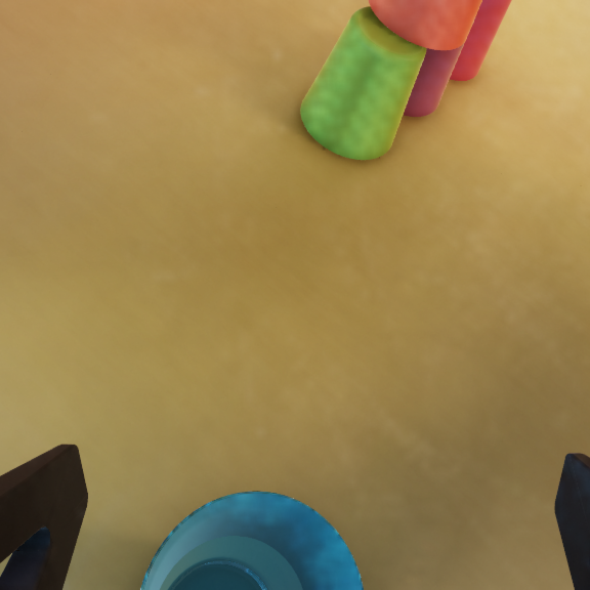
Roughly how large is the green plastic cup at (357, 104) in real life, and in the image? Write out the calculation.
Actual span: about 8.9 cm
Endpoints: (330, 151), (398, 34)
Span in the image = sqrt((398 - 330)^2 + (151 - 34)^2) = 135 px
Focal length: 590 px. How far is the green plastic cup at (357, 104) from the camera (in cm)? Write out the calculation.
Distance from the camera = focal length * actual span / span in the image = 590 * 8.9 / 135 = 38.9 cm
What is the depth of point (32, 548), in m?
0.099
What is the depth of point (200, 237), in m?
0.359
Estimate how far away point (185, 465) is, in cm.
28.8
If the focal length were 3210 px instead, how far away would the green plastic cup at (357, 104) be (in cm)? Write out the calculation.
Distance from the camera = focal length * actual span / span in the image = 3210 * 8.9 / 135 = 211.6 cm
